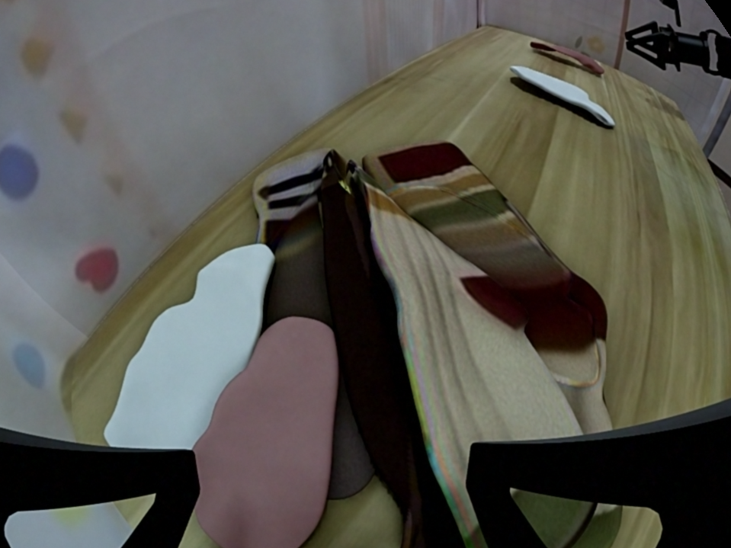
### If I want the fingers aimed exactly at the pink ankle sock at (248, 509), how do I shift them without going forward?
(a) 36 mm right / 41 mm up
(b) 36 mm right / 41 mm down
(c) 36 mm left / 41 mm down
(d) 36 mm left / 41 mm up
(c)

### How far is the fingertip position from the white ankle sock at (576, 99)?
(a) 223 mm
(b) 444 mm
(b)

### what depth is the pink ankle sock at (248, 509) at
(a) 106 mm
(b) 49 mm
(a)

